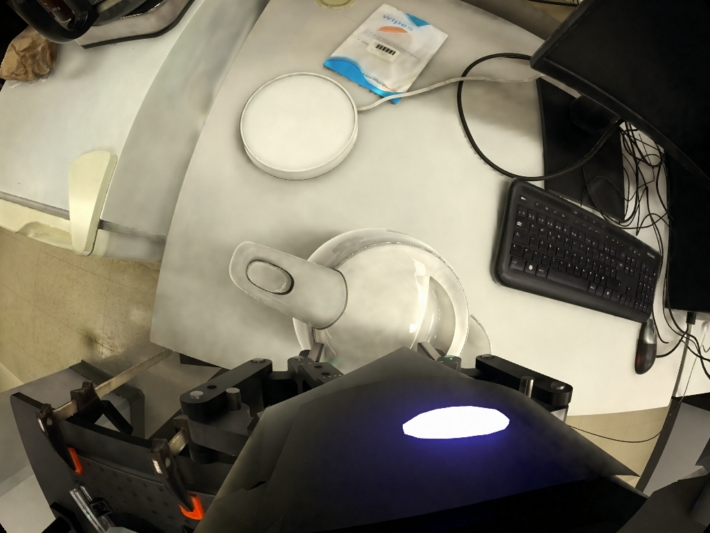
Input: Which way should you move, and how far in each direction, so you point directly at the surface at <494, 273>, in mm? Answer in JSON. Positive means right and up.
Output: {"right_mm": 188, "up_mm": 55}
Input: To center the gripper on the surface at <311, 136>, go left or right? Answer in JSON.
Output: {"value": "left"}
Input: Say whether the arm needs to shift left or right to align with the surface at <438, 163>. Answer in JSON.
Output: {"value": "right"}
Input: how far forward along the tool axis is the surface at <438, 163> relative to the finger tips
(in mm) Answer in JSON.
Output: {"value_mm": 213}
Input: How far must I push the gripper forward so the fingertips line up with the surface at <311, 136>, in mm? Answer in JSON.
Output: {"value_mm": 174}
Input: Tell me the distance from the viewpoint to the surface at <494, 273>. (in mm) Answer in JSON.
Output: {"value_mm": 398}
